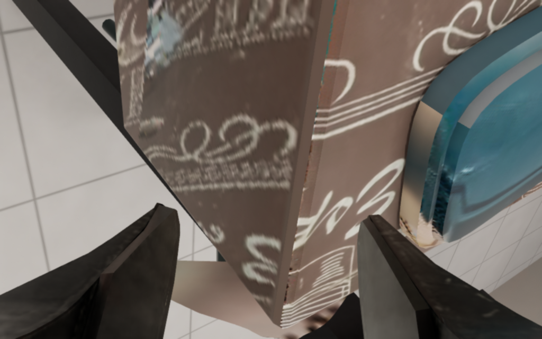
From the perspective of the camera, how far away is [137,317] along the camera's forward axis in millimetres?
111

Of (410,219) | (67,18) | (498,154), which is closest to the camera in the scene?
(498,154)

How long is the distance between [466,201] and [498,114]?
50 mm

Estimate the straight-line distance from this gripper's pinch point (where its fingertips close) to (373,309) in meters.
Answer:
0.04

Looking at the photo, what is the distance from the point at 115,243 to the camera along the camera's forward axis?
0.11m

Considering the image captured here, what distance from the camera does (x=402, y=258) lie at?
10.9cm

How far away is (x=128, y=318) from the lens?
10.4 cm

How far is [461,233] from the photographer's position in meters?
0.29

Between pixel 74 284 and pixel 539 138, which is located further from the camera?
pixel 539 138

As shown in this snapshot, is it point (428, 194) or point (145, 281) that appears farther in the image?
point (428, 194)

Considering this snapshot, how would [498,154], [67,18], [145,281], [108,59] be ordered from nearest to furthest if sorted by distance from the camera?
[145,281]
[498,154]
[108,59]
[67,18]

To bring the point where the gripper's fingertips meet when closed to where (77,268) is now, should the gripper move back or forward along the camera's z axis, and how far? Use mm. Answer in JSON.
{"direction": "back", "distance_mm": 43}

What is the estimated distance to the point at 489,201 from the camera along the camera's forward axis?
282 millimetres

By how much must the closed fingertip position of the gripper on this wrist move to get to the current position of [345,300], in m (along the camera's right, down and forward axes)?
(0.056, 0.088, 0.284)

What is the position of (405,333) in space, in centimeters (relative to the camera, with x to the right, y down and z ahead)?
(2.2, 2.7, 9.4)

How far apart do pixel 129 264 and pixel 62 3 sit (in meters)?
0.75

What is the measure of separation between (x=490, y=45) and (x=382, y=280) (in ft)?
0.51

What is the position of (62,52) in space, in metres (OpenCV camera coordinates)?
(-0.259, -0.145, 0.714)

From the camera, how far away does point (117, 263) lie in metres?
0.10

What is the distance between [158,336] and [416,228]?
0.18 meters

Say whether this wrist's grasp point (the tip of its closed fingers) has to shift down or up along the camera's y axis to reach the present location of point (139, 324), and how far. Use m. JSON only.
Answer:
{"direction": "down", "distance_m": 0.021}

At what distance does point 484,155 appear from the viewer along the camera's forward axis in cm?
24.9

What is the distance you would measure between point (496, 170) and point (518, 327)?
0.20 meters

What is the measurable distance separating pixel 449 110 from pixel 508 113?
3.2cm

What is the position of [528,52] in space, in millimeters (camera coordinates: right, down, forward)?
(105, -47, 234)

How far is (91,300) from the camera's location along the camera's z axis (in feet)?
0.30

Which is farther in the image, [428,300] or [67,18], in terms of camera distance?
[67,18]
